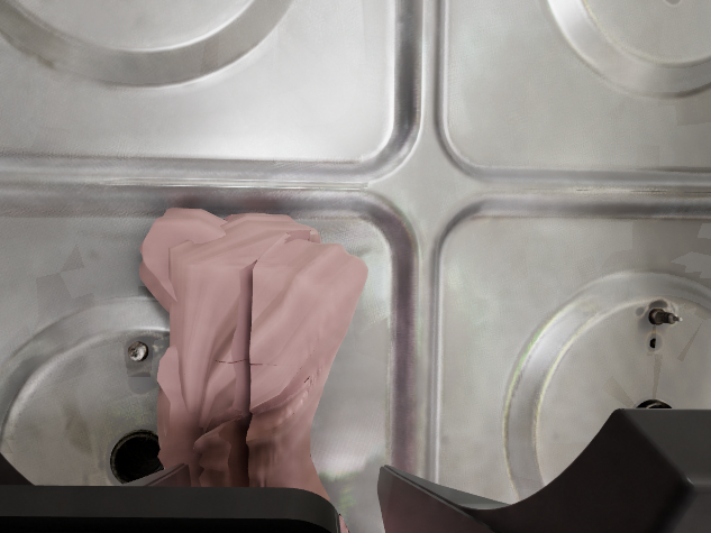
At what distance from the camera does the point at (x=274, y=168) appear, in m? 0.20m.
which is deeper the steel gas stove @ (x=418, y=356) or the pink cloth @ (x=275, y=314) The farther one is the steel gas stove.
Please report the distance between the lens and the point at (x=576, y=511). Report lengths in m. Maybe 0.06m.
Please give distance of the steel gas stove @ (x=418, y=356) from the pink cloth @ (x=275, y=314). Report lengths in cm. Around 9cm, point to point.
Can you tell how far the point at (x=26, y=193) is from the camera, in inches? The point at (x=26, y=193) sits about 7in away.
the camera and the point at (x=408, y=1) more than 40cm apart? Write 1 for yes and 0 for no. 0
